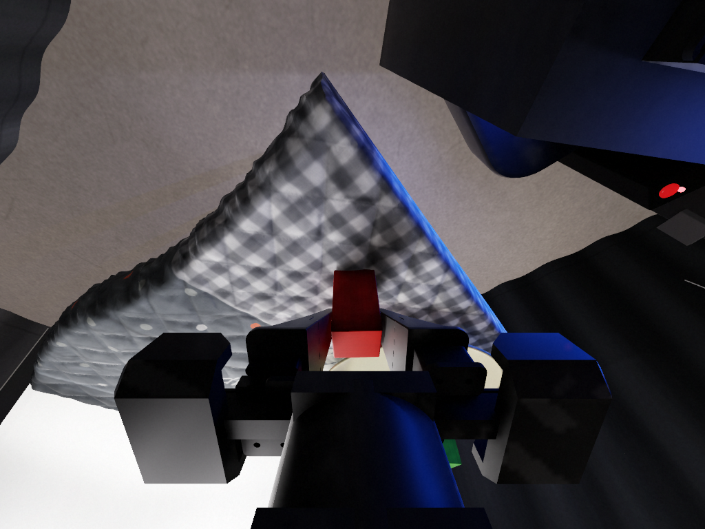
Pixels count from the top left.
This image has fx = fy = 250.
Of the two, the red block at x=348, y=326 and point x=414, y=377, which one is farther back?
The red block at x=348, y=326
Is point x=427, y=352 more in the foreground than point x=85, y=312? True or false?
True
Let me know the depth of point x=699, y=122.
About 14 centimetres
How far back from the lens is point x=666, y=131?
About 14 centimetres
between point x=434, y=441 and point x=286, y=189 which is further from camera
Point x=286, y=189
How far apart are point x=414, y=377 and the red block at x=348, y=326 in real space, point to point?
About 7 centimetres
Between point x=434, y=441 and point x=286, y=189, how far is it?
About 14 centimetres
